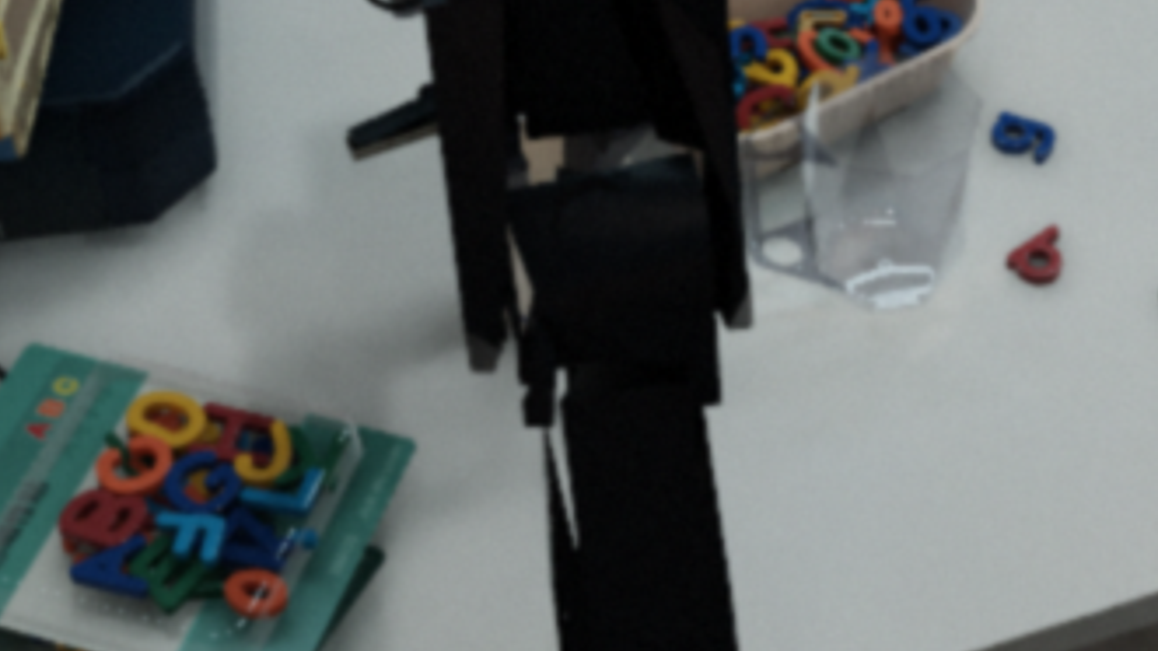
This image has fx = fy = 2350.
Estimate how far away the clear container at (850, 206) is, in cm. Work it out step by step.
True span ≈ 11.5 cm
Edge pixels: (840, 296), (870, 49)
Apparent span = √((870 − 840)² + (296 − 49)²) = 249 px
Depth = focal length × true span / apparent span = 2350 × 11.5 / 249 = 108.5 cm
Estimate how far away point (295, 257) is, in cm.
111.8
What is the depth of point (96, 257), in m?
1.118
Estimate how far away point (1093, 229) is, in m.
1.130
